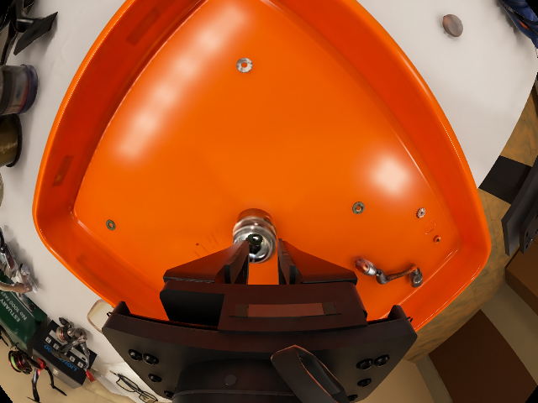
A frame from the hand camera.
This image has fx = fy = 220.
> Please report the left/right offset of pixel (x=319, y=232) from the gripper. Tell me briefly.
46 mm right, more or less.
> how far do the fingers have to go forward to get to the brown knob @ (x=455, y=29)
Tell me briefly.
It's 31 mm.
> Estimate how far from the lens the reel handle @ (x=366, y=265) is. Tell me briefly.
It's about 188 mm away.
> What is the distance that the fingertips are from pixel (x=187, y=220)? Tell me briefly.
Estimated at 69 mm.
> How far forward, along the gripper's axis, is pixel (x=319, y=232) from the tips of the jaws? Tell me briefly.
I'd say 33 mm.
> which way to nudge the arm for the reel handle, left or right
Tell me briefly.
Right, that's it.
> Compute the left/right, up/down and forward/back components of the move to pixel (x=451, y=107), in the hand frame. Answer in a sentence.
The move is 177 mm right, 113 mm up and 42 mm forward.
